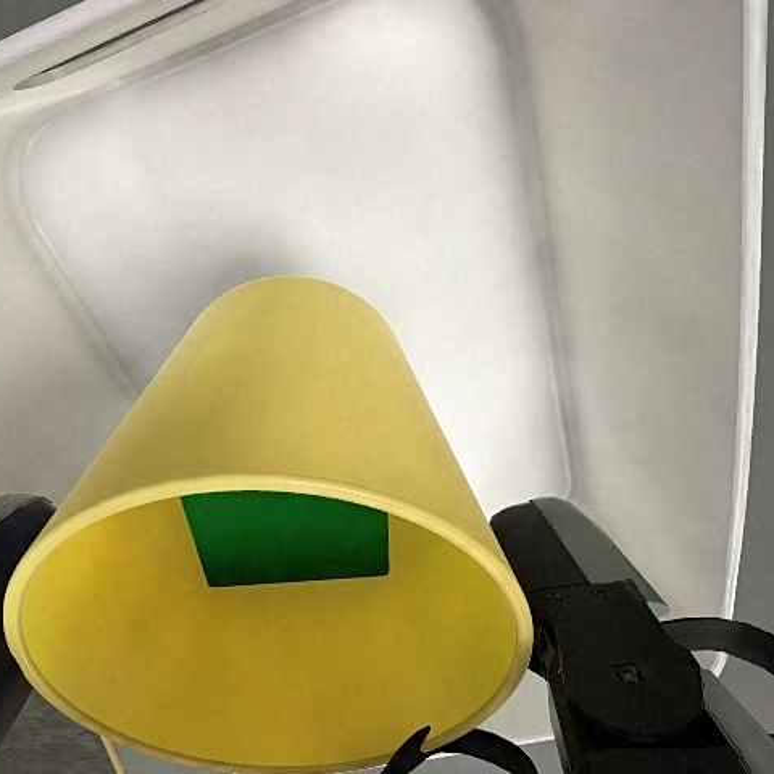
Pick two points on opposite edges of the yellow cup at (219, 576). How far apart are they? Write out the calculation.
Actual size ≈ 7.5 cm
Edges: (24, 674), (456, 458)
Apparent size = √((456 - 24)² + (674 - 458)²) = 483 px
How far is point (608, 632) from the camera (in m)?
0.079
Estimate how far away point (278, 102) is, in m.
0.186
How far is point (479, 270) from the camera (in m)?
0.217
